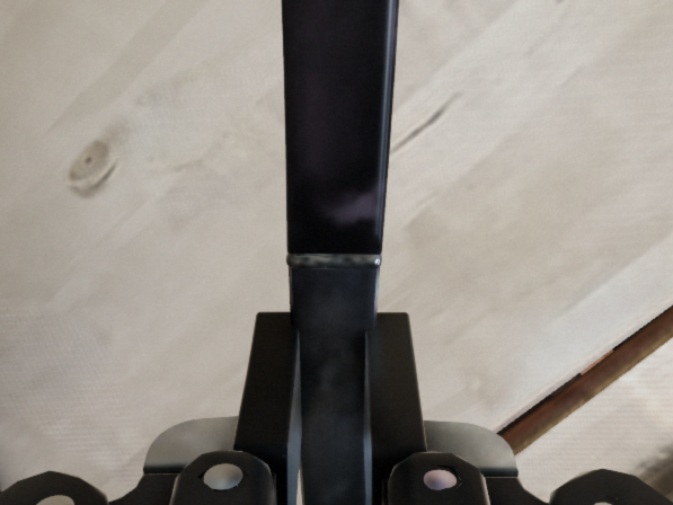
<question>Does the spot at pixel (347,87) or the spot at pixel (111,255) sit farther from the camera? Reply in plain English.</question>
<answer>Between the spot at pixel (111,255) and the spot at pixel (347,87), the one that lies farther from the camera is the spot at pixel (111,255).</answer>
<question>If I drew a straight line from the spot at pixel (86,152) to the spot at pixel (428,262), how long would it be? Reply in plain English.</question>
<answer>distance from the spot at pixel (86,152) to the spot at pixel (428,262) is roughly 12.5 centimeters</answer>
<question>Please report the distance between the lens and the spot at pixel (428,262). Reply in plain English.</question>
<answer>From the viewpoint of this photo, the spot at pixel (428,262) is 32.5 centimeters away.</answer>
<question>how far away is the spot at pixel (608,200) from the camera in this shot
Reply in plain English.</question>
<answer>The camera's distance to the spot at pixel (608,200) comes out to 31.3 centimeters.</answer>
